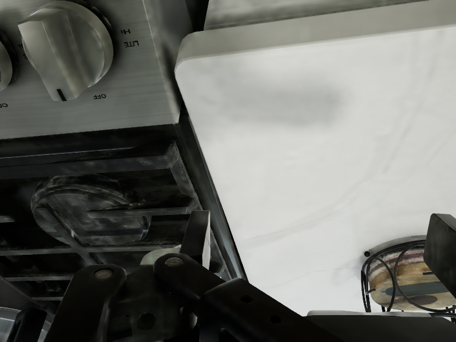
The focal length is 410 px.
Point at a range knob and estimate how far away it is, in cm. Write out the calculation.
Location: (48, 44)
Endpoints: (33, 67), (103, 24)
Size in pixels = √((103 - 33)² + (67 - 24)²) = 82 px
Real size ≈ 4.7 cm
Depth = focal length × real size / size in pixels = 410 × 4.7 / 82 = 23.5 cm
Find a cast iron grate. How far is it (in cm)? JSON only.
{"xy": [165, 151], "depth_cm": 28.7}
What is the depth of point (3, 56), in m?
0.252
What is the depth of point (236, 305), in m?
0.089
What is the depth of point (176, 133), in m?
0.298
